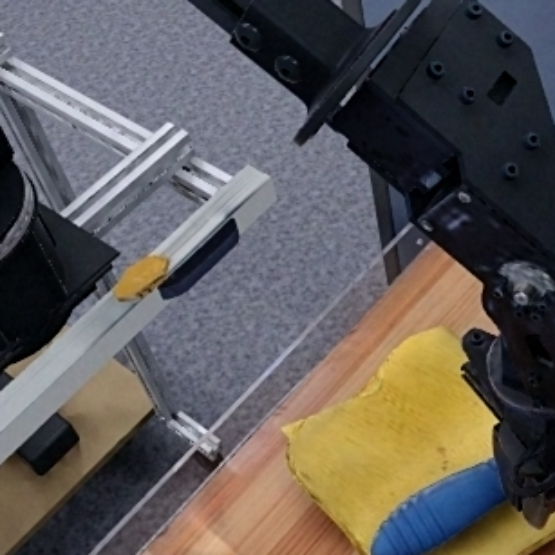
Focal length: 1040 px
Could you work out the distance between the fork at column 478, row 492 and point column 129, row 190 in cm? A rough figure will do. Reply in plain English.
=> I'd say 30 cm.
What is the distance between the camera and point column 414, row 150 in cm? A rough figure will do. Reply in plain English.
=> It's about 29 cm away.
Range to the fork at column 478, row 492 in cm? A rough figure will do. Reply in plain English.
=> Depth: 44 cm.
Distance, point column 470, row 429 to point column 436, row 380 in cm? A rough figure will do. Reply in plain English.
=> Around 3 cm.
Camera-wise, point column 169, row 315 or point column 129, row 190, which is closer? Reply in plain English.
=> Pretty sure it's point column 129, row 190.
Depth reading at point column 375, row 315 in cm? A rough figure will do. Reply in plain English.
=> The depth is 55 cm.
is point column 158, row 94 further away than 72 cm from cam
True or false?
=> true
